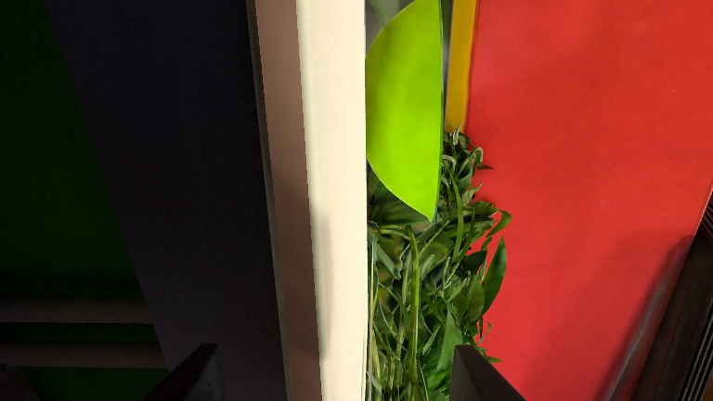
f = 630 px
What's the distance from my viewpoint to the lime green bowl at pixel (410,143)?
43 cm.

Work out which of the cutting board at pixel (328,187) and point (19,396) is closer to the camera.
The cutting board at pixel (328,187).

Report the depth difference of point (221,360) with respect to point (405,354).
-48 cm.

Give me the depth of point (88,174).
81 cm.

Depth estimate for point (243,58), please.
11 cm.

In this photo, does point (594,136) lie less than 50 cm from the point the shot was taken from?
No.

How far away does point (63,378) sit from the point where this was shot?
108 cm.

